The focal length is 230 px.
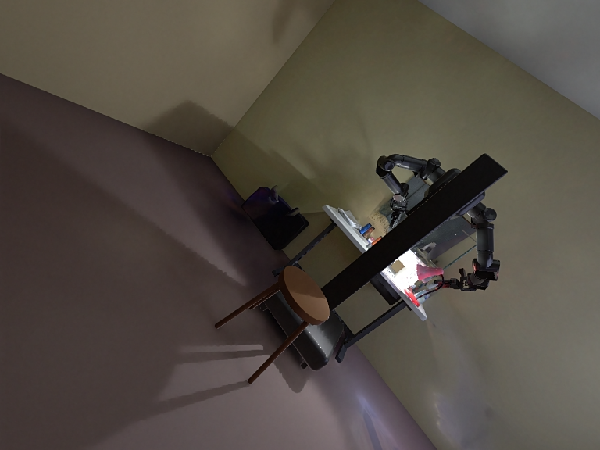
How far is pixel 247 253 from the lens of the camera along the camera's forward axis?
2005mm

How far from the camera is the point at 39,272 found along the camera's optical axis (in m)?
0.858

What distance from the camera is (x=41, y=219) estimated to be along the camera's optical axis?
3.242ft

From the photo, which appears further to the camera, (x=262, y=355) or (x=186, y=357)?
(x=262, y=355)

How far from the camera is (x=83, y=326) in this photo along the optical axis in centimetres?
84.2

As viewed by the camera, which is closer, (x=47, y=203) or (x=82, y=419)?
(x=82, y=419)

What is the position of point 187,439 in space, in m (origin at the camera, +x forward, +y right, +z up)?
(0.829, -0.399, -0.758)

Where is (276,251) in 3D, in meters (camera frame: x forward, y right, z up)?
(2.472, -0.243, -0.276)

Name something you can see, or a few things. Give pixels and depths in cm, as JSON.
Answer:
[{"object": "stool", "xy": [298, 297], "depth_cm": 111.7}]

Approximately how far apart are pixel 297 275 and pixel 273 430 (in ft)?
2.319

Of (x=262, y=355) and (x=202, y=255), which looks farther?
(x=202, y=255)

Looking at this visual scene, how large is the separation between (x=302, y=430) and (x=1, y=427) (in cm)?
111.2

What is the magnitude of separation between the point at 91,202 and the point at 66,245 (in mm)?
329

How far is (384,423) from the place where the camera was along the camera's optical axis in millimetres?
1730

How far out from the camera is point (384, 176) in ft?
5.190

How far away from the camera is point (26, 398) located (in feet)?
2.099

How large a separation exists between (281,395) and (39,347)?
1.026 metres

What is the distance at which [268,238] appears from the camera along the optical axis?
2.431m
